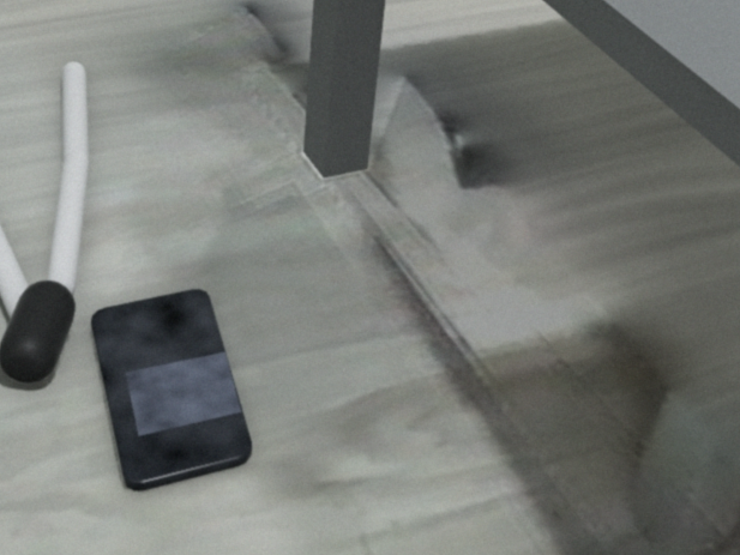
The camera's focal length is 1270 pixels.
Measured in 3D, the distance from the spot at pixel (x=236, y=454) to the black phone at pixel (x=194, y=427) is 3.5 cm.
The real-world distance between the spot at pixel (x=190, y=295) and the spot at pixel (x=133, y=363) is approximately 7.8 cm.
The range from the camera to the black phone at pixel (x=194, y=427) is 79.3 cm.
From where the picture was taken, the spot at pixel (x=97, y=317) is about 86.4 cm away.
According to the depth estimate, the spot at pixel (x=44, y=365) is 80.3 cm from the camera.
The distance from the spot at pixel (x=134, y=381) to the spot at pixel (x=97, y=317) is 6.9 cm.
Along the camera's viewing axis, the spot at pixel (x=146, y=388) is 81.4 cm out.
